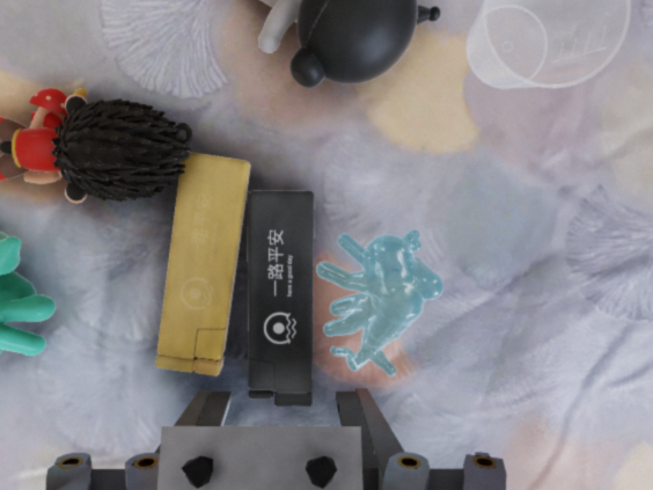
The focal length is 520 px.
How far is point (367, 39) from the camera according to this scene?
15.7 centimetres

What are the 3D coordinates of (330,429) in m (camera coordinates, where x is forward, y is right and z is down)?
(0.070, 0.001, 0.025)

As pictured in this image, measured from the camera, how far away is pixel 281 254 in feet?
0.611

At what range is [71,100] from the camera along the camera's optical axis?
6.72 inches

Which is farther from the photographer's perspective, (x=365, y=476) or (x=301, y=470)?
(x=365, y=476)

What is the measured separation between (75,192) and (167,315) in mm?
53

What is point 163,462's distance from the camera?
2.67 inches

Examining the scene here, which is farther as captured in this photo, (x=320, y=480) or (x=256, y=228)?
(x=256, y=228)

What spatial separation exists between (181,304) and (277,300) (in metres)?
0.035

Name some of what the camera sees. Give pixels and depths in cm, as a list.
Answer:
- black rectangular box (288, 377): 19.1 cm
- gold lighter (205, 302): 18.7 cm
- light blue animal toy (405, 275): 17.7 cm

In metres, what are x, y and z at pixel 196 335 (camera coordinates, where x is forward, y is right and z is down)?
(0.188, -0.048, 0.033)

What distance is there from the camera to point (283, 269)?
0.187 meters

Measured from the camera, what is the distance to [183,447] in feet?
0.225

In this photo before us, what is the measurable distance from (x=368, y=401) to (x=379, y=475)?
1.74 inches

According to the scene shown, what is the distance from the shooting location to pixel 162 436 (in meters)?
0.069

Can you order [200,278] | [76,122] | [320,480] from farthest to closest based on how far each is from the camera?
[200,278] → [76,122] → [320,480]

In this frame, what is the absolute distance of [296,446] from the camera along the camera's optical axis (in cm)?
7.0
